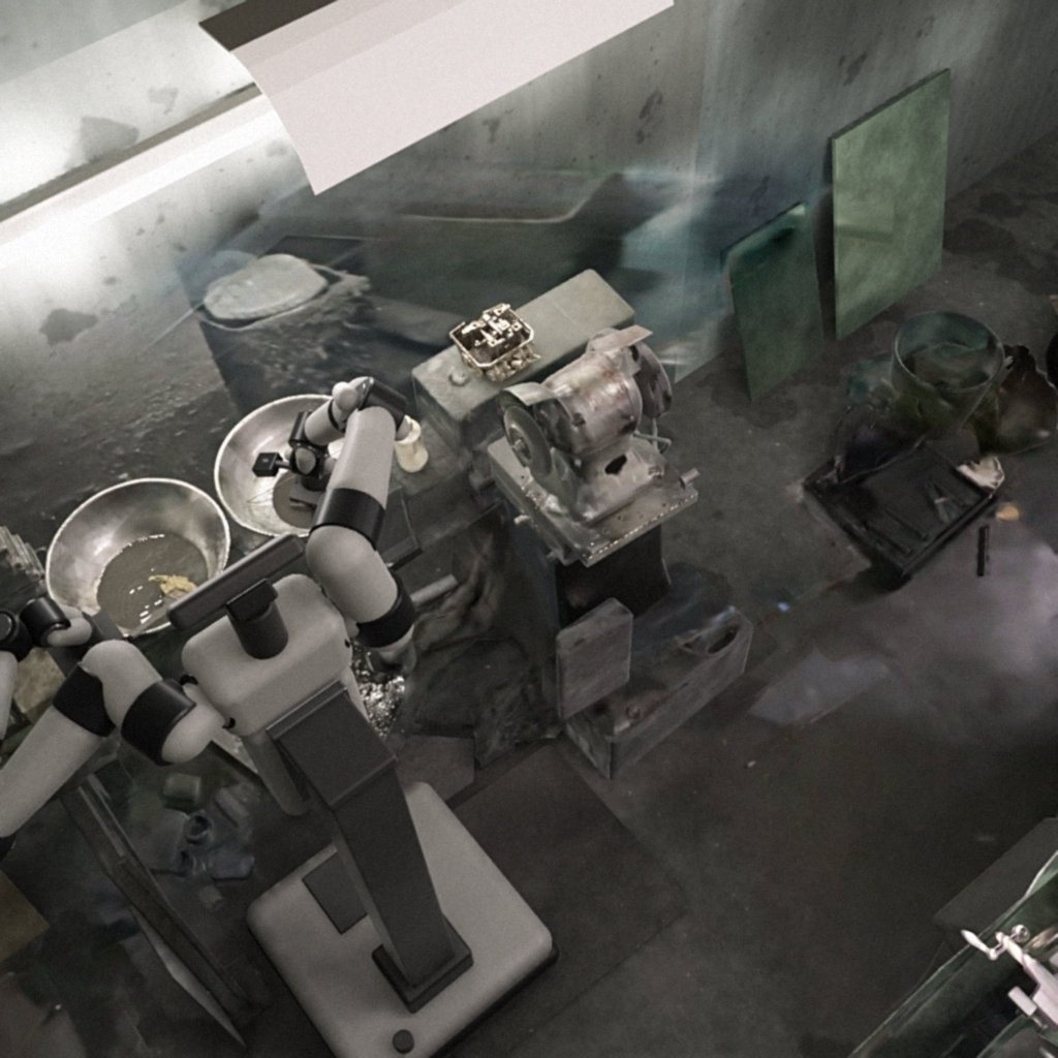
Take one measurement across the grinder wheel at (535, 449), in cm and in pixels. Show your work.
Real size: about 12.9 cm
Endpoints: (509, 406), (550, 474)
Apparent size = sqrt((550 - 509)^2 + (474 - 406)^2) = 79 px
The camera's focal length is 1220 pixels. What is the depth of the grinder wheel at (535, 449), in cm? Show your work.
Distance from the camera = focal length * real size / apparent size = 1220 * 12.9 / 79 = 199.2 cm
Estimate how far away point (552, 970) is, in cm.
260.9
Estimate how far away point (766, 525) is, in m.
3.238
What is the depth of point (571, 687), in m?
2.594
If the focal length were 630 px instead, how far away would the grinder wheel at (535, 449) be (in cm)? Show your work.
Distance from the camera = focal length * real size / apparent size = 630 * 12.9 / 79 = 102.9 cm
